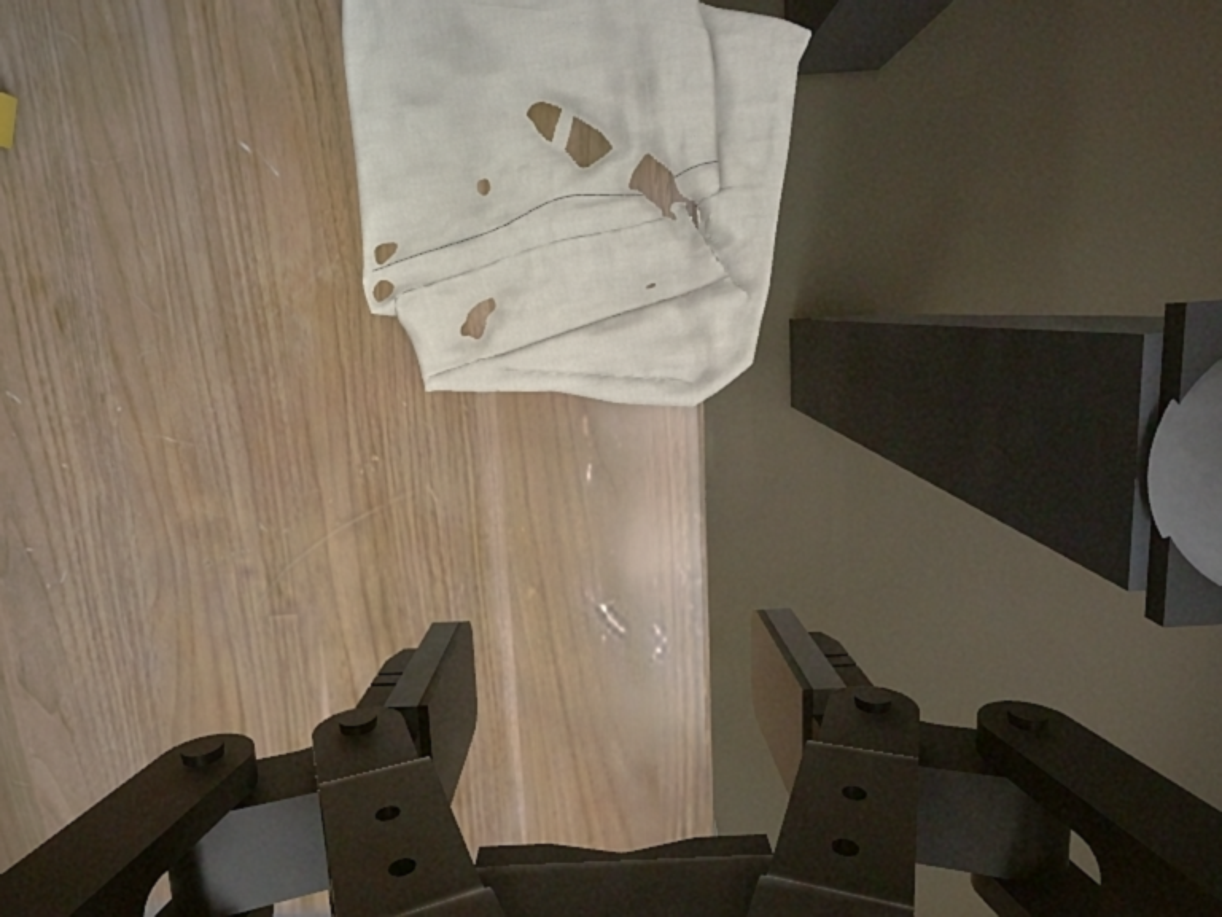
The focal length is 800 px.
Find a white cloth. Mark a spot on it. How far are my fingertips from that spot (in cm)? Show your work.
Where the fingertips would meet: pixel (613, 669), depth ≈ 15.2 cm
White cloth: pixel (443, 97), depth ≈ 38.7 cm
Forward = object depth − fingertip depth = 38.7 − 15.2 = 23.5 cm
Right of the fingertips ≈ -8.2 cm
Down from the fingertips ≈ -21.5 cm
Total distance = √(forward² + right² + down²) = √(23.5² + (-8.2)² + (-21.5)²) = 32.9 cm
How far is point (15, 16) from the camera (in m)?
0.387
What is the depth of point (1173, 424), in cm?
40.3
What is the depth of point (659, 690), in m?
0.448
